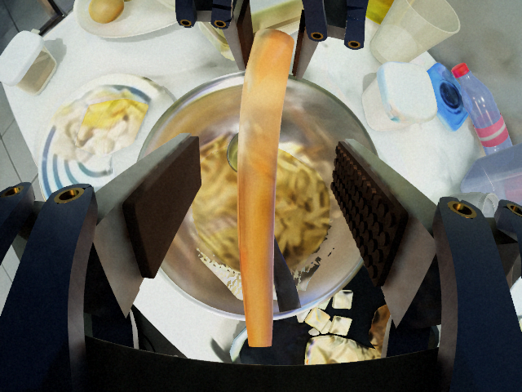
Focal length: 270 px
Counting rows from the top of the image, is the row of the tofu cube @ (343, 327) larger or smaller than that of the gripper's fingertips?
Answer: Larger.
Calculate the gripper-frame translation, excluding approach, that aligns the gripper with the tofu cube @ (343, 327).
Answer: 0.095 metres right, then 0.236 metres down.
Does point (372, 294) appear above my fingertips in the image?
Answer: No.
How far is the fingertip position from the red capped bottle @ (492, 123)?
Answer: 0.418 metres.
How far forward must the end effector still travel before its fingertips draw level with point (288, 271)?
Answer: 0.062 metres.
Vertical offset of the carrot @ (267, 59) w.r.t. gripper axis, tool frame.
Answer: 0.041 metres up.
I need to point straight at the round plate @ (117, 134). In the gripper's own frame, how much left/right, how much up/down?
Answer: 0.176 metres left, then 0.026 metres down.
